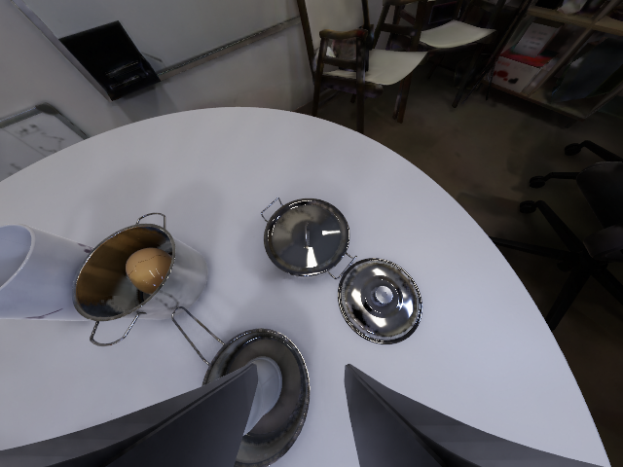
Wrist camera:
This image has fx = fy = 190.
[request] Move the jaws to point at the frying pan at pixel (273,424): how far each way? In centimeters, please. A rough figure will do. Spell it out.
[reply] three centimetres to the left, then thirteen centimetres down
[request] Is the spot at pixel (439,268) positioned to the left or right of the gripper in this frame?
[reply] right
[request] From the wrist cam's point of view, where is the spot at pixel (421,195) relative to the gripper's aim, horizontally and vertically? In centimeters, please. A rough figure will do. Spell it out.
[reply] seventeen centimetres to the right, then six centimetres up
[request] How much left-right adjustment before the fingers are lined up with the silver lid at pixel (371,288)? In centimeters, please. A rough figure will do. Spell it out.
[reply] seven centimetres to the right
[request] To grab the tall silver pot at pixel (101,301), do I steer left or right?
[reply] left
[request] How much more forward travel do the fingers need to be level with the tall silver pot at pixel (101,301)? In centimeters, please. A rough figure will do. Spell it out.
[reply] nine centimetres
